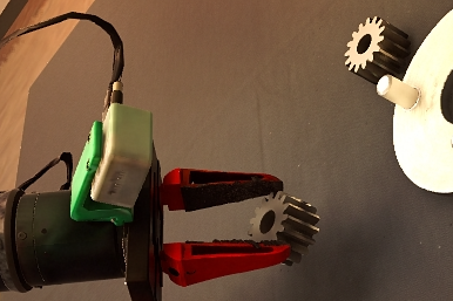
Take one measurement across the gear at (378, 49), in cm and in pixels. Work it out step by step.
Physical span ≈ 4.2 cm
Opposite edges: (363, 78), (392, 24)
Span in the image = √((392 − 363)² + (78 − 24)²) = 61 px
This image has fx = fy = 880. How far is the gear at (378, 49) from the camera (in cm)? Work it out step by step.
Distance from the camera = focal length × physical span / span in the image = 880 × 4.2 / 61 = 60.6 cm
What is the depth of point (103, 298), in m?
0.875
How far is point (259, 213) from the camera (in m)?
0.559
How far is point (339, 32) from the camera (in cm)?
69.0
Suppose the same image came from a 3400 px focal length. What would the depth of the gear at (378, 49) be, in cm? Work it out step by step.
Distance from the camera = focal length × physical span / span in the image = 3400 × 4.2 / 61 = 234.1 cm
